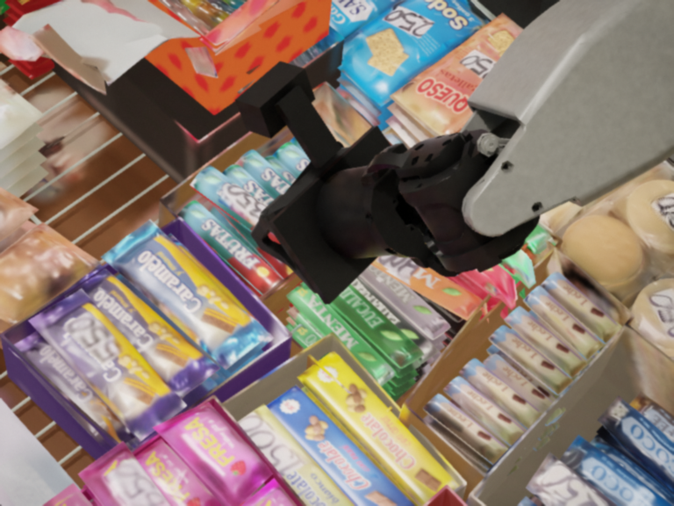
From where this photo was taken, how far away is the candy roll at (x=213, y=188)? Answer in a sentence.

The candy roll at (x=213, y=188) sits about 4.1 ft away.

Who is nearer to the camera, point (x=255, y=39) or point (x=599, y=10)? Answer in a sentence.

I'd say point (x=599, y=10).

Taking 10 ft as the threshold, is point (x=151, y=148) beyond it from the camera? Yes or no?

No.

